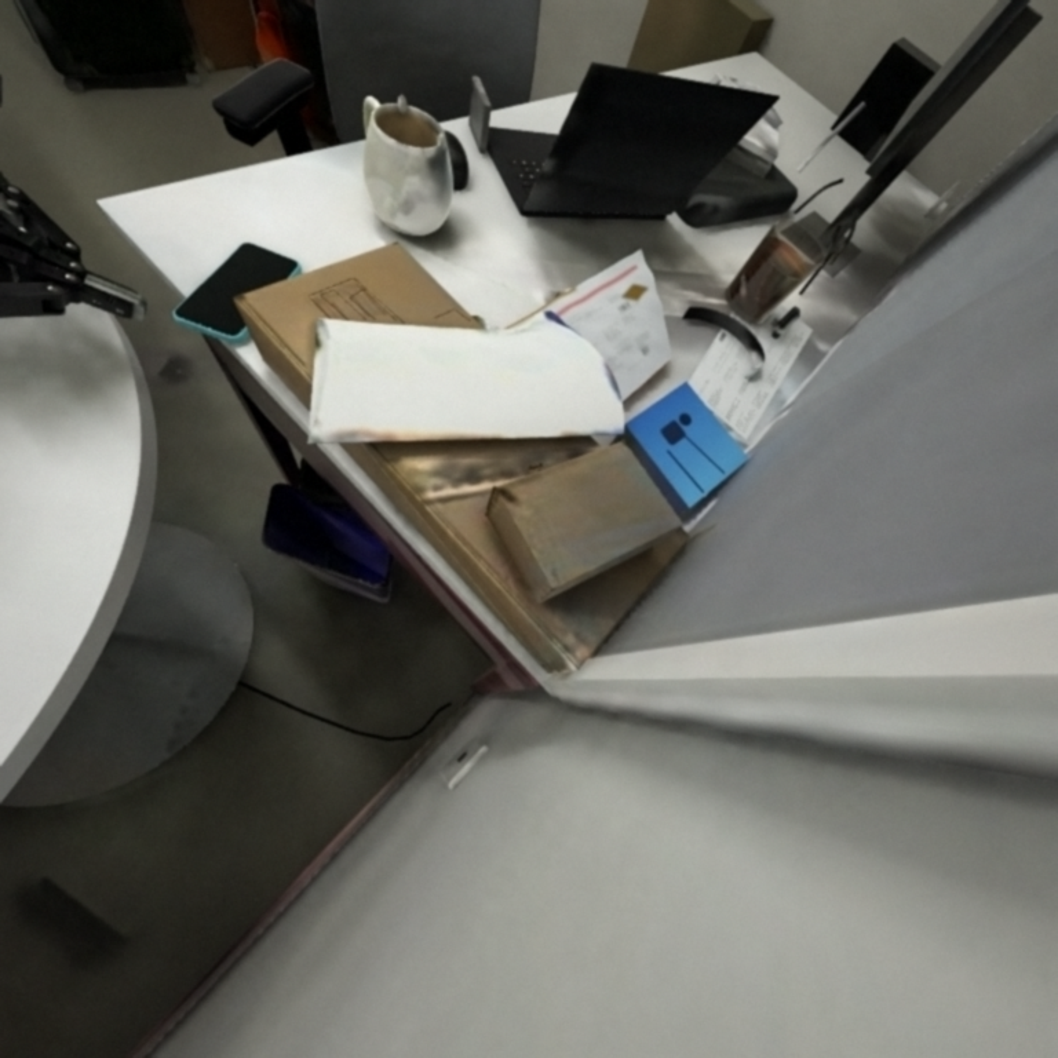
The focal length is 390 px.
**Could you tell me how long the small brown cardboard box at (x=571, y=511) is in the real world?
Options: 4.8 centimetres | 8.1 centimetres | 13.6 centimetres**
13.6 centimetres

**Planning a pinch grasp: is the cream mug narrower than the 20 centimetres finger gap?
Options: No | Yes**
Yes

**Looking at the picture, what's the actual width of the small brown cardboard box at (x=571, y=511)?
Options: 5.7 centimetres | 24.4 centimetres | 15.0 centimetres | 9.2 centimetres**
9.2 centimetres

**what depth is the blue bin at (x=320, y=537) at
Options: 186.2 centimetres | 98.3 centimetres**
98.3 centimetres

